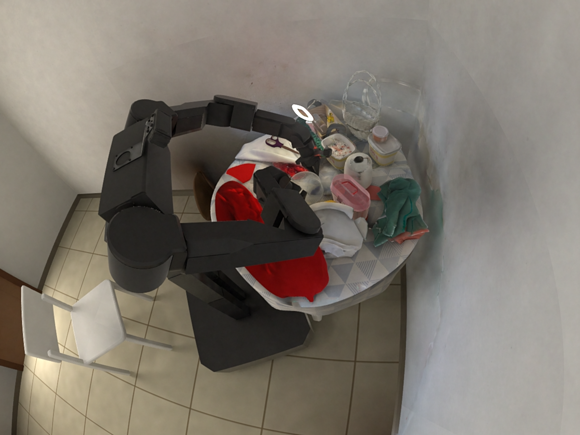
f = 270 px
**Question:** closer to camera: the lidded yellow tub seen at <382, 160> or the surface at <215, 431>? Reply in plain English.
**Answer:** The lidded yellow tub seen at <382, 160>, it seems.

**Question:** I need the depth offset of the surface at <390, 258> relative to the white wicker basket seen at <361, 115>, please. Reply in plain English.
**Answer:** Depth difference is -11.9 in.

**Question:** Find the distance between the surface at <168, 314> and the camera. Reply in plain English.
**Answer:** Estimated at 64.6 in.

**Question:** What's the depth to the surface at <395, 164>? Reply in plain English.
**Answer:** 41.8 in.

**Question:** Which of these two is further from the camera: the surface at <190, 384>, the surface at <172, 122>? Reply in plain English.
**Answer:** The surface at <190, 384> is deeper.

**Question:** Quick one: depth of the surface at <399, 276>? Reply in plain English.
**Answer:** Estimated at 59.9 in.

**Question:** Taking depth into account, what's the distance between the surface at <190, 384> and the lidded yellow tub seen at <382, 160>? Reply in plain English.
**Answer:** About 63.7 in, straight-line.

